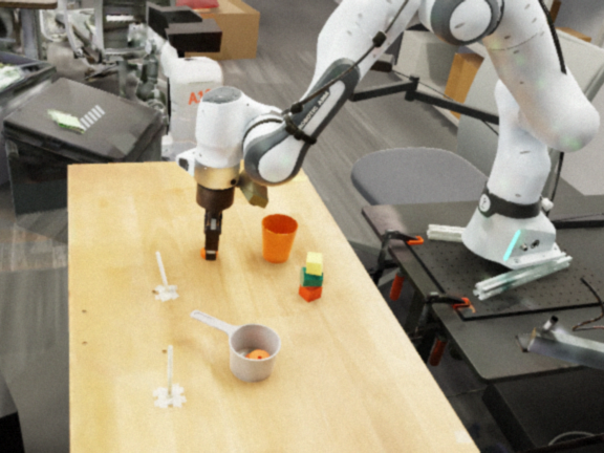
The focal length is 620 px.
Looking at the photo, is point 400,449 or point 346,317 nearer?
point 400,449

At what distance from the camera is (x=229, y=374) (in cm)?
102.7

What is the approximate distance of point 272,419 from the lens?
0.962 m

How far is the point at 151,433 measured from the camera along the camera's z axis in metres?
0.911

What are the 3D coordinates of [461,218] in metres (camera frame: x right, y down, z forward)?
(0.416, -0.020, 1.616)

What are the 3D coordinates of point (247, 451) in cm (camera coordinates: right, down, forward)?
(-8.0, 33.1, 90.8)

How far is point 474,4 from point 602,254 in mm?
870

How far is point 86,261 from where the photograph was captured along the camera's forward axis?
4.006 feet

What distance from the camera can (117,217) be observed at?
1363 millimetres

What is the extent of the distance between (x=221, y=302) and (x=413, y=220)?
613 millimetres

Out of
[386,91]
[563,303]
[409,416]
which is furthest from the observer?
[386,91]

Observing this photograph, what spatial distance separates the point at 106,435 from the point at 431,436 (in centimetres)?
49.7

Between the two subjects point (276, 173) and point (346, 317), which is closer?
point (276, 173)

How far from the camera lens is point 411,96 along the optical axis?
1.706 metres

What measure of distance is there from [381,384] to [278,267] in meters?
0.349

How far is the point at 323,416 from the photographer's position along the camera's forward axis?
3.220 ft

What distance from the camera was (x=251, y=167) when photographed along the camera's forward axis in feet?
3.472
